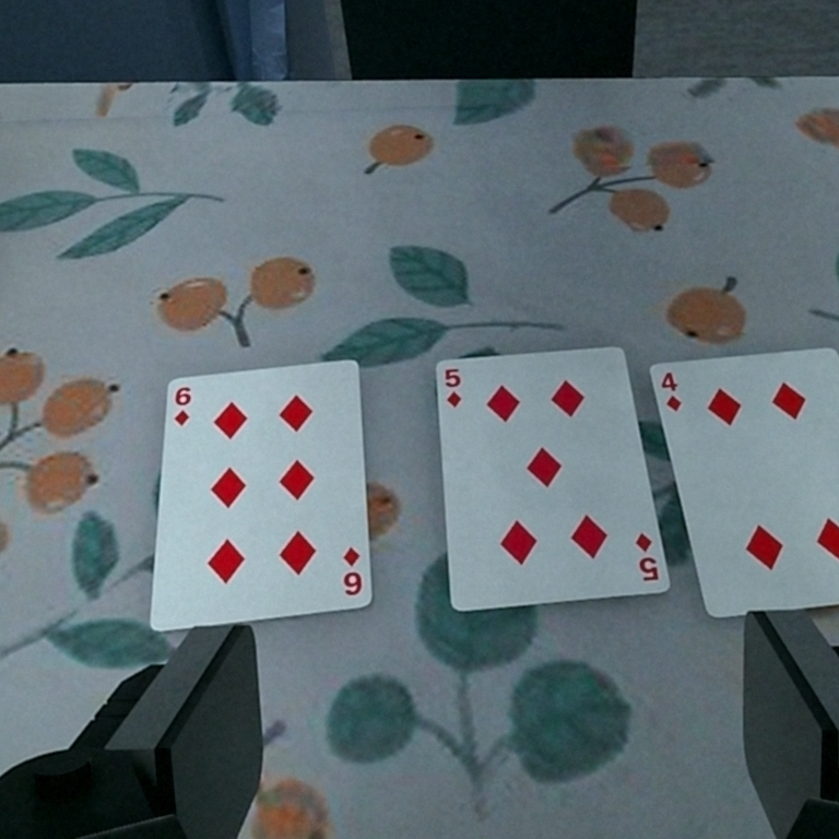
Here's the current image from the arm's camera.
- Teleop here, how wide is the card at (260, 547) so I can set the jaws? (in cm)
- Close to 5.7 centimeters.
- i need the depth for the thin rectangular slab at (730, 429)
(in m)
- Somewhere near 0.346 meters.
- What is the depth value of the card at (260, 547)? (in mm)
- Close to 326 millimeters.
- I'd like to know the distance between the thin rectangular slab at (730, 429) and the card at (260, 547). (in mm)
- I get 135 millimeters.
